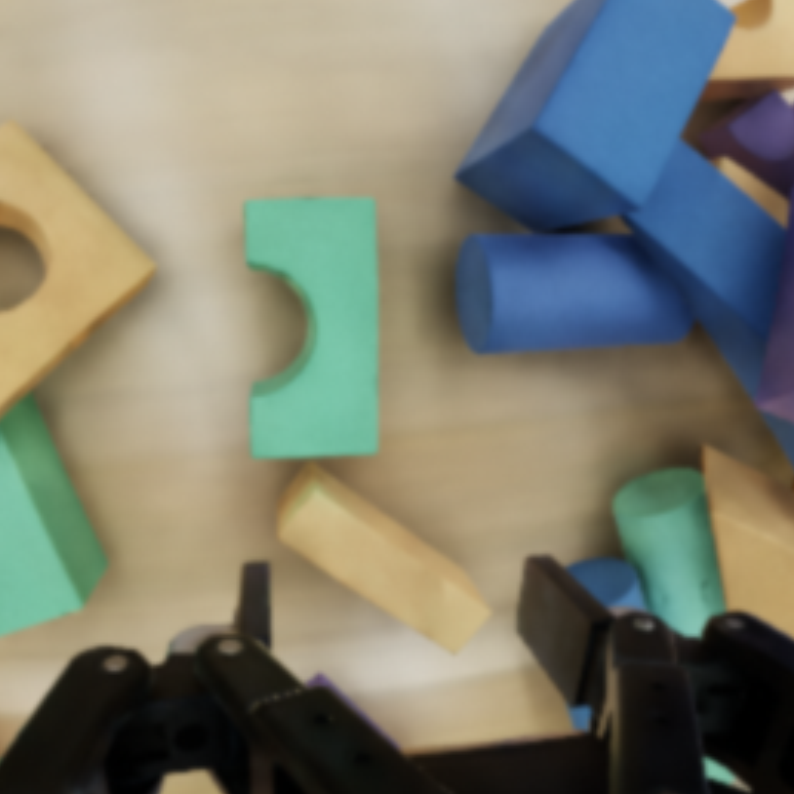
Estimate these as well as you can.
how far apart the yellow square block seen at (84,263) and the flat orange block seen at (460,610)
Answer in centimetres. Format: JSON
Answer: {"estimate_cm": 16.2}
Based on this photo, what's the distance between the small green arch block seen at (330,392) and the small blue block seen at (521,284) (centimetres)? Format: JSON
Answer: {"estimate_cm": 6.5}
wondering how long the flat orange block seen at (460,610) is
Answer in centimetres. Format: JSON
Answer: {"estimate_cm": 7.8}
